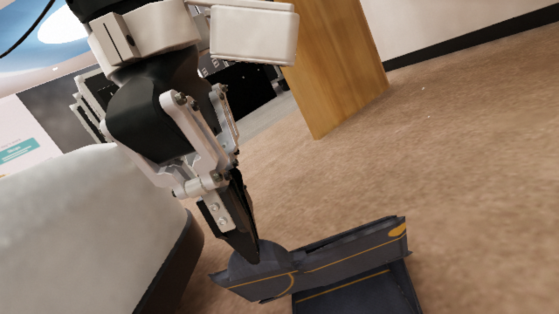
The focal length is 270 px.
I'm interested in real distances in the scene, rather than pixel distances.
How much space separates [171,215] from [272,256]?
0.247m

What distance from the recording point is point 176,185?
0.139 metres

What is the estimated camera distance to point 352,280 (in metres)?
0.288

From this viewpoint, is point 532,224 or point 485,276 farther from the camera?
point 532,224

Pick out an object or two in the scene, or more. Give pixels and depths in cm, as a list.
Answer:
- denim trousers (339, 266): 21.3 cm

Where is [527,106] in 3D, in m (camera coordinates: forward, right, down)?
(0.457, 0.424, -0.086)

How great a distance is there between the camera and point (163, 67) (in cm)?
12.7

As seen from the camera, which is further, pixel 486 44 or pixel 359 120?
pixel 486 44

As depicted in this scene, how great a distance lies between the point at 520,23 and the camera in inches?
32.46

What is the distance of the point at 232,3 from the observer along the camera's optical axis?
4.82 inches

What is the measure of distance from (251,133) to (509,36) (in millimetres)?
1124

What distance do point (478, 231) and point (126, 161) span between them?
42.2 centimetres

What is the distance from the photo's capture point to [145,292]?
285mm

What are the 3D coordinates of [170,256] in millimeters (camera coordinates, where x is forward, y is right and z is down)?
(336, -137, 126)

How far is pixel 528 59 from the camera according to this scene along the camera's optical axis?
2.051 feet

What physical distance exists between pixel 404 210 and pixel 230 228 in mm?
297

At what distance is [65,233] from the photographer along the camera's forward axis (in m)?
0.230

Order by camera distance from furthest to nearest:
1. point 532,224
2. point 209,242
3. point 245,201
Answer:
point 209,242 → point 532,224 → point 245,201
